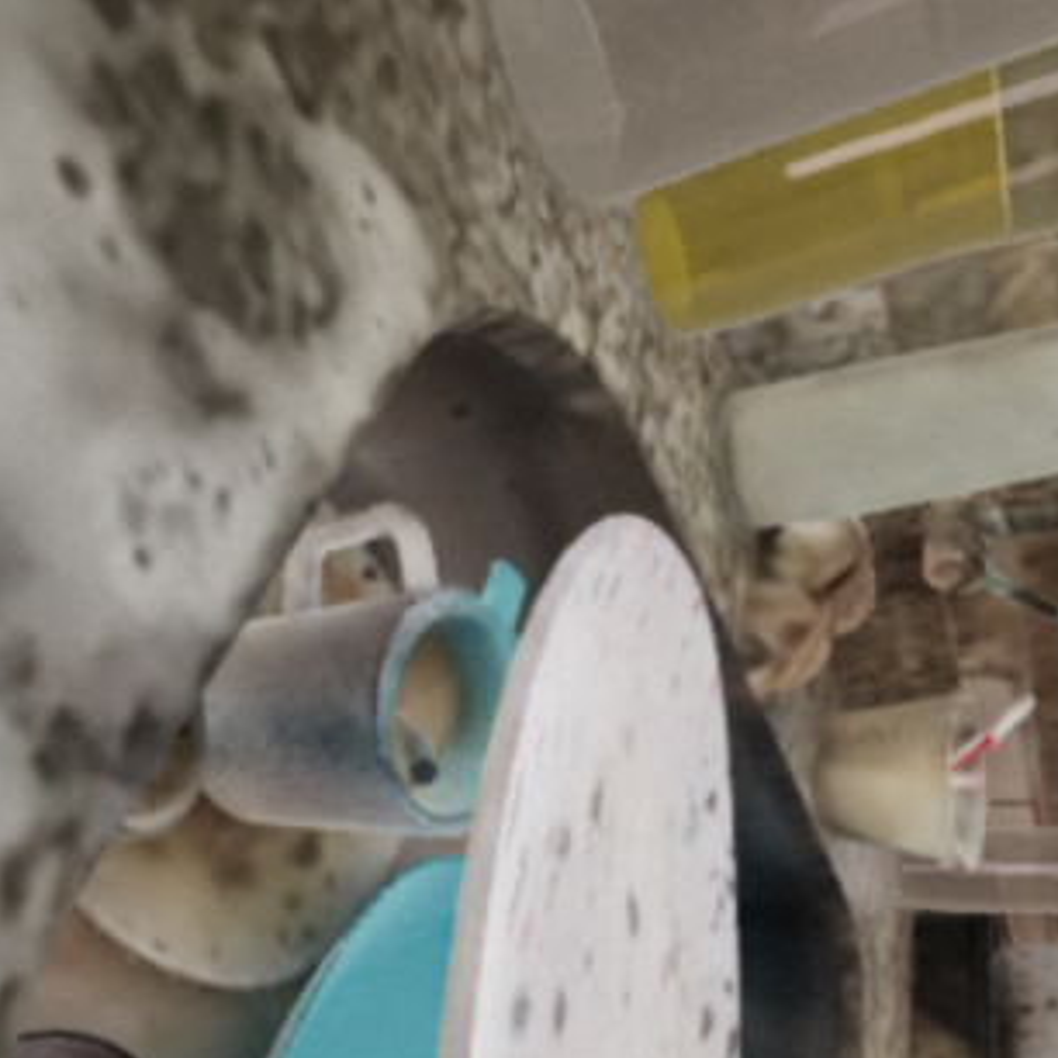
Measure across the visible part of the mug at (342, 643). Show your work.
True span ~ 10.7 cm
Edge pixels: (336, 829), (347, 512)
Span in pixels = sqrt((347 - 336)**2 + (829 - 512)**2) = 317 px
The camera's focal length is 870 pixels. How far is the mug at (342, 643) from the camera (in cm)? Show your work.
Depth = focal length * true span / span in pixels = 870 * 10.7 / 317 = 29.4 cm
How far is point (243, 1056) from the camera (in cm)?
32.8
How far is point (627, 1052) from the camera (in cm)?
14.7
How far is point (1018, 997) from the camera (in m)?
0.685
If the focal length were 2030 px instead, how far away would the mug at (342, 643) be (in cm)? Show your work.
Depth = focal length * true span / span in pixels = 2030 * 10.7 / 317 = 68.5 cm
